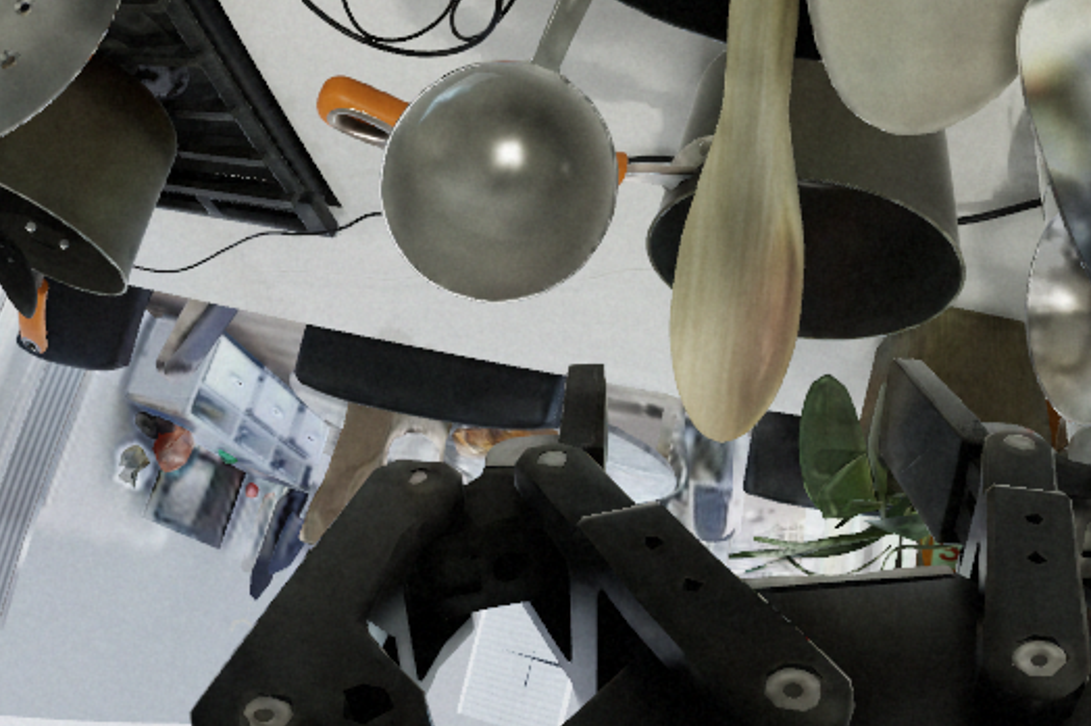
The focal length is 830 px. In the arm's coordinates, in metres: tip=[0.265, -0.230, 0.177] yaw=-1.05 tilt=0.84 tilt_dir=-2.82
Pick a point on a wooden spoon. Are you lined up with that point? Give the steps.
Wooden spoon: at (756, 288)
Spot straight below the gripper: (791, 29)
Gap right in the image ≈ 0.005 m, after correcting for the viewing angle (in raw pixels, the point is left of the landing spot)
Gap up in the image ≈ -0.048 m
Image right, in the arm's axes = (cos(yaw), sin(yaw)) = (cos(-1.05), sin(-1.05)) = (0.498, -0.867)
Image up, in the arm's axes = (-sin(yaw), cos(yaw)) = (0.867, 0.498)
Move = gap right * image right + gap up * image up = 0.005 * (0.498, -0.867) + (-0.048) * (0.867, 0.498) = (-0.039, -0.028) m
Target = tip + move = (0.265, -0.230) + (-0.039, -0.028) = (0.226, -0.258) m
Length of the move = sqrt((-0.039)^2 + (-0.028)^2) = 0.048 m
Lined up (within 0.02 m)? 0.048 >= 0.02, so no
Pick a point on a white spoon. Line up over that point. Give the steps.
White spoon: at (915, 23)
Spot straight below the gripper: (791, 29)
Gap right in the image ≈ 0.034 m
Gap up in the image ≈ 0.006 m
Image right, in the arm's axes = (cos(yaw), sin(yaw)) = (cos(-1.05), sin(-1.05)) = (0.498, -0.867)
Image up, in the arm's axes = (-sin(yaw), cos(yaw)) = (0.867, 0.498)
Move = gap right * image right + gap up * image up = 0.034 * (0.498, -0.867) + 0.006 * (0.867, 0.498) = (0.022, -0.026) m
Target = tip + move = (0.265, -0.230) + (0.022, -0.026) = (0.287, -0.256) m
Length of the move = sqrt(0.022^2 + (-0.026)^2) = 0.034 m
Lined up before the move (within 0.02 m)? 0.034 >= 0.02, so no
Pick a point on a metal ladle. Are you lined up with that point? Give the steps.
Metal ladle: at (534, 154)
Spot straight below the gripper: (791, 29)
Gap right in the image ≈ -0.071 m
Gap up in the image ≈ -0.059 m
Image right, in the arm's axes = (cos(yaw), sin(yaw)) = (cos(-1.05), sin(-1.05)) = (0.498, -0.867)
Image up, in the arm's axes = (-sin(yaw), cos(yaw)) = (0.867, 0.498)
Move = gap right * image right + gap up * image up = -0.071 * (0.498, -0.867) + (-0.059) * (0.867, 0.498) = (-0.087, 0.032) m
Target = tip + move = (0.265, -0.230) + (-0.087, 0.032) = (0.178, -0.198) m
Length of the move = sqrt((-0.087)^2 + 0.032^2) = 0.093 m
Lined up (within 0.02 m)? 0.093 >= 0.02, so no
